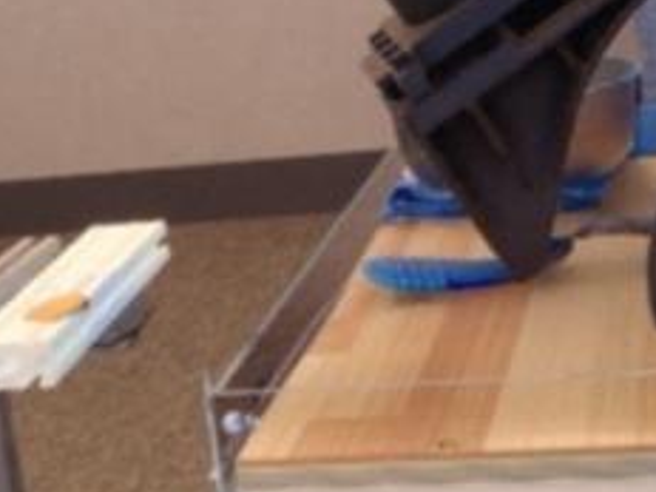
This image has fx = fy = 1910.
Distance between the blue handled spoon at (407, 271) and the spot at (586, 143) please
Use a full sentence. From the blue handled spoon at (407, 271) to the spot at (586, 143) it is 0.5 ft.
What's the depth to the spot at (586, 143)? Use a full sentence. Relative to the camera, the spot at (586, 143) sits at a depth of 2.7 ft.
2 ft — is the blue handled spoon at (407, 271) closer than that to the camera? no
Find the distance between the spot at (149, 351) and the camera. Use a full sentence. In this image, the depth of the spot at (149, 351) is roughly 8.4 ft.
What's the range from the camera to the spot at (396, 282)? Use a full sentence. The distance between the lens and the spot at (396, 282) is 2.4 ft.
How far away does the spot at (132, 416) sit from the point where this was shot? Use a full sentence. The distance between the lens and the spot at (132, 416) is 7.5 ft.
